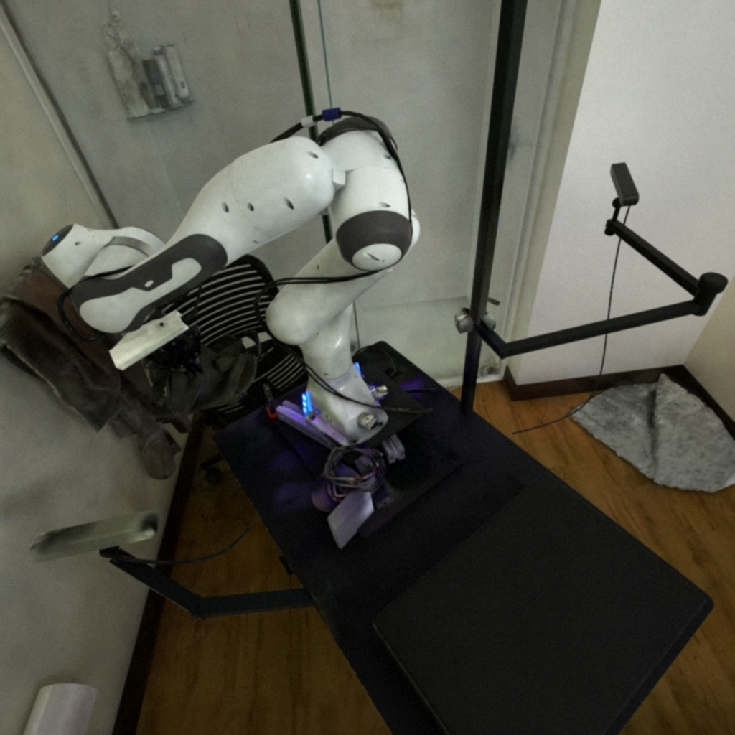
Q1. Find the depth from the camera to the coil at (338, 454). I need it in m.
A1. 1.02 metres

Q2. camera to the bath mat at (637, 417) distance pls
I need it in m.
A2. 2.03 metres

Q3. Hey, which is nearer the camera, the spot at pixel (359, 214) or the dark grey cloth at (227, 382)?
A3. the spot at pixel (359, 214)

